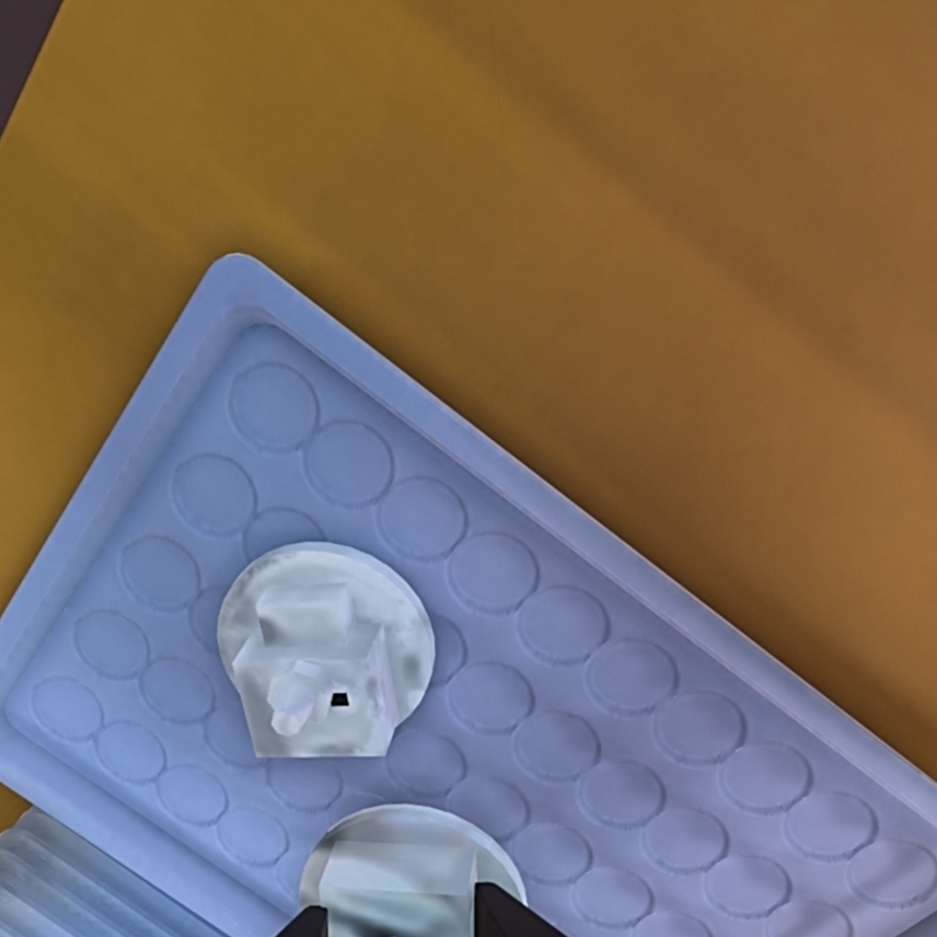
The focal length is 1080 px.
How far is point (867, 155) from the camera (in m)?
0.130
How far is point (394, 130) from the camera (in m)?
0.140
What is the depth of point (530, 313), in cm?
14.7
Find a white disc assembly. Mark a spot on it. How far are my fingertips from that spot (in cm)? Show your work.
Where the fingertips would meet: at (400, 935), depth ~ 14.6 cm
White disc assembly: at (347, 683), depth ~ 14.7 cm
Ahead = object depth - fingertip depth = 14.7 - 14.6 = 0.1 cm
Right of the fingertips ~ -0.7 cm
Down from the fingertips ~ -3.4 cm
Total distance = sqrt(ahead**2 + right**2 + down**2) = sqrt(0.1**2 + (-0.7)**2 + (-3.4)**2) = 3.5 cm
